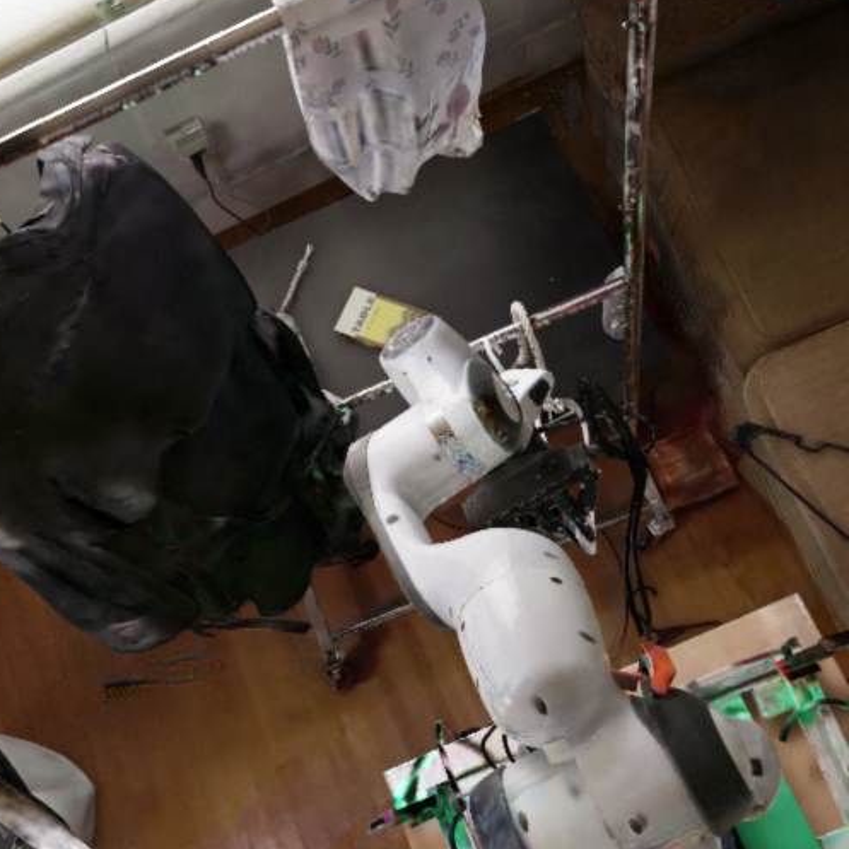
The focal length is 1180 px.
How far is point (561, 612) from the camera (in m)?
0.890
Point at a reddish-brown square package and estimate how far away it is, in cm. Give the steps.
Position in the image: (687, 477)
Edge pixels: (657, 479), (722, 454)
Size in pixels = √((722 − 657)² + (479 − 454)²) = 70 px
Actual size ≈ 13.4 cm
Distance from the camera = focal length × actual size ÷ size in pixels = 1180 × 13.4 ÷ 70 = 225.9 cm
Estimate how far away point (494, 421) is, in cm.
111.1
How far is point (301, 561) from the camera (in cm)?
181.7
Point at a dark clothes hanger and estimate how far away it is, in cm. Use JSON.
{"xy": [740, 438], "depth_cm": 194.2}
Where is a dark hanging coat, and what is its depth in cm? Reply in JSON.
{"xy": [169, 479], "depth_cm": 136.2}
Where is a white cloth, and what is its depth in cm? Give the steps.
Position in the image: (361, 60)
Edge pixels: (301, 110), (485, 25)
Size in pixels = √((485 − 301)² + (110 − 25)²) = 203 px
Actual size ≈ 18.2 cm
Distance from the camera = focal length × actual size ÷ size in pixels = 1180 × 18.2 ÷ 203 = 105.8 cm
